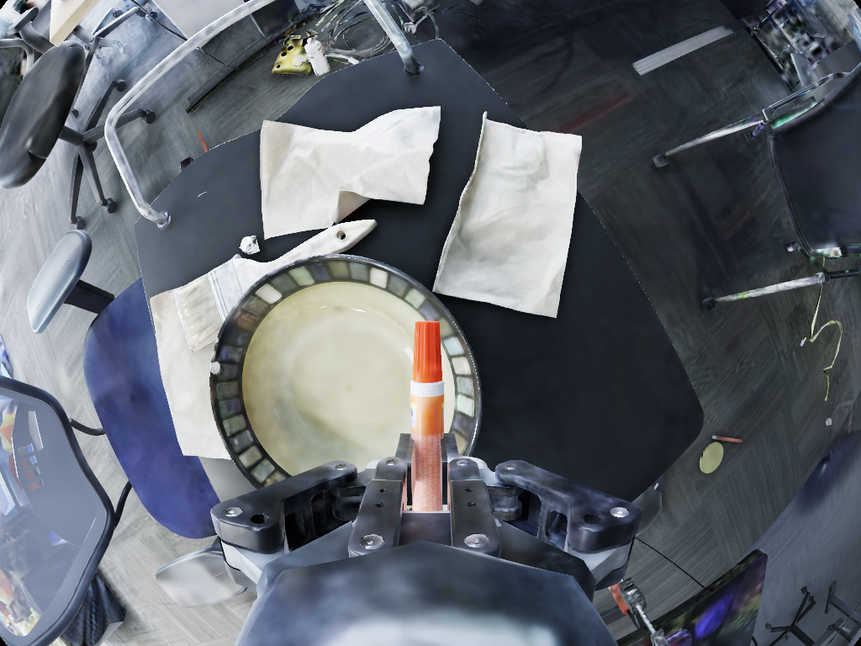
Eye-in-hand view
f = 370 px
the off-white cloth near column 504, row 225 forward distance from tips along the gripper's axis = 11.7 cm.
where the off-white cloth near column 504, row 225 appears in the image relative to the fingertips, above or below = Above.
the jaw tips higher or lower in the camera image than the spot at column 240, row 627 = Higher.
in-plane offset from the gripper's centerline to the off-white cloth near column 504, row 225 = Right by 6.2 cm, then up by 14.2 cm.
